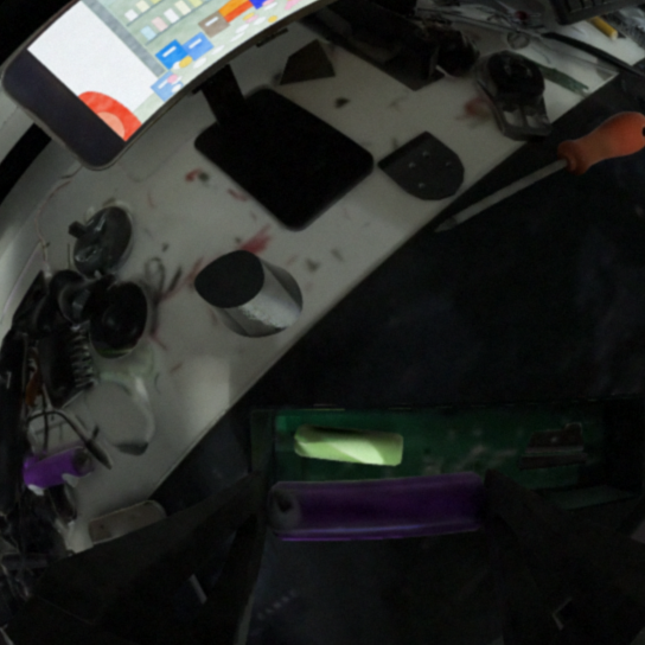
closest to lens, the phone playing cartoon @ <112, 93> or the black phone desk stand @ <288, 154>: The phone playing cartoon
larger camera distance the purple cylinder @ <359, 516> or the orange screwdriver @ <601, 141>: The orange screwdriver
the spot at <306, 144> depth estimate: 19.8 cm
